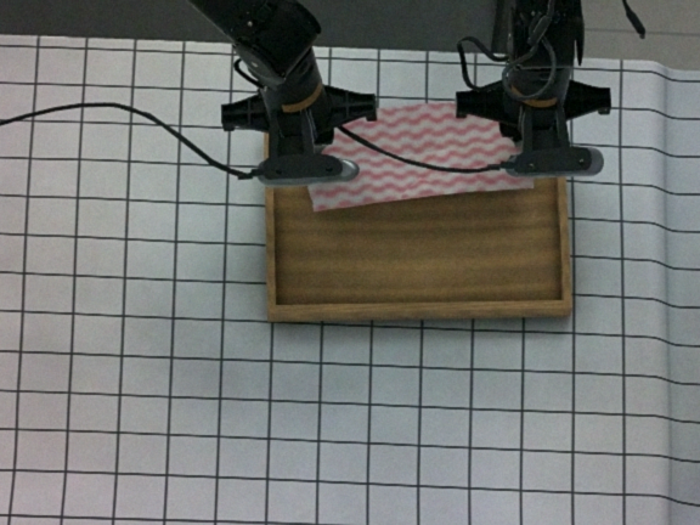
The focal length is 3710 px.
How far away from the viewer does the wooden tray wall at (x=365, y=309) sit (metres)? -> About 3.52 metres.
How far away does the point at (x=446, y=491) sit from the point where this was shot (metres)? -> About 3.49 metres.
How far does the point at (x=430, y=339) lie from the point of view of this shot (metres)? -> About 3.54 metres.
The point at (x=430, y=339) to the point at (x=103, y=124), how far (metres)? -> About 0.38 metres.
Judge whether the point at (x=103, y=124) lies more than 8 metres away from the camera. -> No.
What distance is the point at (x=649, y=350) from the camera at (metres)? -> About 3.54 metres.
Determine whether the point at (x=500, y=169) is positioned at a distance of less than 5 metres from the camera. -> Yes.
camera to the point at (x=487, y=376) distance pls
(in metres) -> About 3.53 metres.
